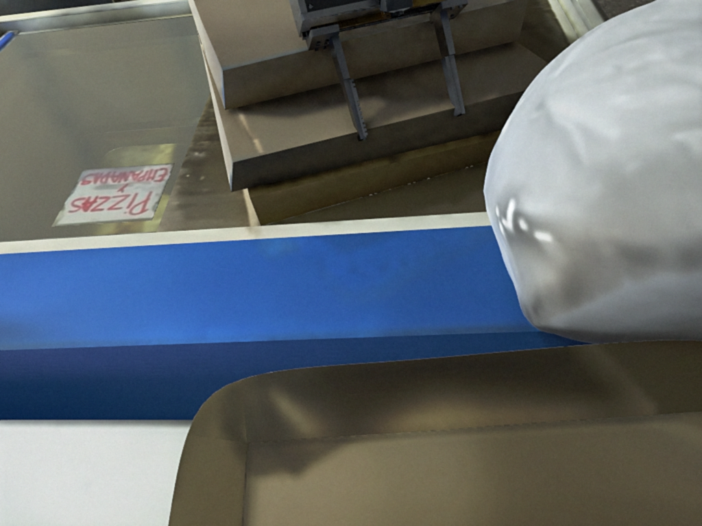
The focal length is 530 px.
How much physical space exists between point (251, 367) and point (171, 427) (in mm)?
88

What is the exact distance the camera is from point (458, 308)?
41.1cm

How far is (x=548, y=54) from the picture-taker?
0.70m

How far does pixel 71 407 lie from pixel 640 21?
637 millimetres

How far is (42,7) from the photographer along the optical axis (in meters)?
1.22

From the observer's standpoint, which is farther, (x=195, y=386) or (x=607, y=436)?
(x=195, y=386)

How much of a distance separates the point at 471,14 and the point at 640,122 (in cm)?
28.1

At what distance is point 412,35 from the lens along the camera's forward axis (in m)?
0.53

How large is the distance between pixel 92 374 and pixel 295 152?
0.28 metres

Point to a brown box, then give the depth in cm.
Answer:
[330, 186], 53.4 cm

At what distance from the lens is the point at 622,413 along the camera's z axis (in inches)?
12.99

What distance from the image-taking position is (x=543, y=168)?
332 millimetres

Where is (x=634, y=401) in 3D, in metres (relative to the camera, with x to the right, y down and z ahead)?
(0.178, 0.087, 0.330)

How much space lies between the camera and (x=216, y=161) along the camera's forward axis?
2.079ft

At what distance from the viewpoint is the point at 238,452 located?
13.51 inches

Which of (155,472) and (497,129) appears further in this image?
(497,129)

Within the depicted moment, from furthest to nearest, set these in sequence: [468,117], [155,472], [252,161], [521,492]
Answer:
[468,117] → [252,161] → [155,472] → [521,492]

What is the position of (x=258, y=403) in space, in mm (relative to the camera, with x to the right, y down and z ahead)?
(-62, 94, 351)
